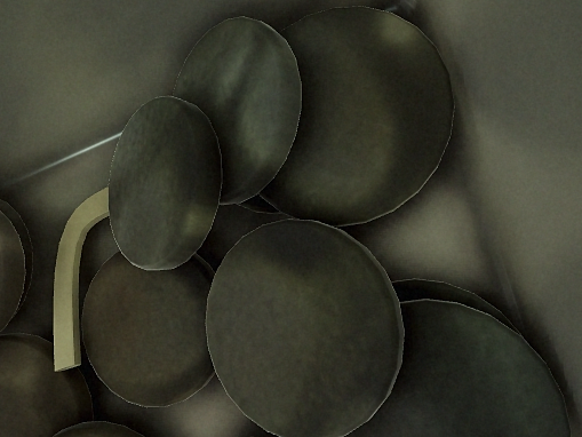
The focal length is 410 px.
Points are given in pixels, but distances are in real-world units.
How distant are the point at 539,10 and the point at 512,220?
0.134 ft

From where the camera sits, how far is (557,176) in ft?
0.22

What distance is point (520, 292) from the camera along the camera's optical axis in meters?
0.09

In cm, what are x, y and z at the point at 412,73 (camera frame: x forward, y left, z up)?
(9.5, -2.8, 3.3)

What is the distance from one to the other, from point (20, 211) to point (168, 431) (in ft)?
0.30

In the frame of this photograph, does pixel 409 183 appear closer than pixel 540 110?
No

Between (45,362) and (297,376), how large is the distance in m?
0.08

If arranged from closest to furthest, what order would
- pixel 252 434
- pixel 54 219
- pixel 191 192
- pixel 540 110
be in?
pixel 540 110 < pixel 191 192 < pixel 252 434 < pixel 54 219

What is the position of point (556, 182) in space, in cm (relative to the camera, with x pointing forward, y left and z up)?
(6.9, -4.4, 0.6)

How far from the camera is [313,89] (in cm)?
10.1

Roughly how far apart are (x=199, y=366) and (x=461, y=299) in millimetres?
69

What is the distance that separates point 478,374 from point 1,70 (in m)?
0.13

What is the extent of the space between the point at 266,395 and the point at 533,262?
0.208ft

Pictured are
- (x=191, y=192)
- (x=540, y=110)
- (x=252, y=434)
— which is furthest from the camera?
(x=252, y=434)

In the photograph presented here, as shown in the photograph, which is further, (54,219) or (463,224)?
(54,219)

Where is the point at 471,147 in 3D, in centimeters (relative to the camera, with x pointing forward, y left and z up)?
(9.8, -4.3, 1.7)

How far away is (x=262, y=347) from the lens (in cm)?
9.3

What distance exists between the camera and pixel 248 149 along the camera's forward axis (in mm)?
91

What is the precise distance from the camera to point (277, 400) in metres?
0.09

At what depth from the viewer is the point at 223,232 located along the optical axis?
0.395ft

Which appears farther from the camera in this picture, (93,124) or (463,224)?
(93,124)

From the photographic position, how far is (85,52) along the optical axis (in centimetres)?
10.3

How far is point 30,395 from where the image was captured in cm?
12.0
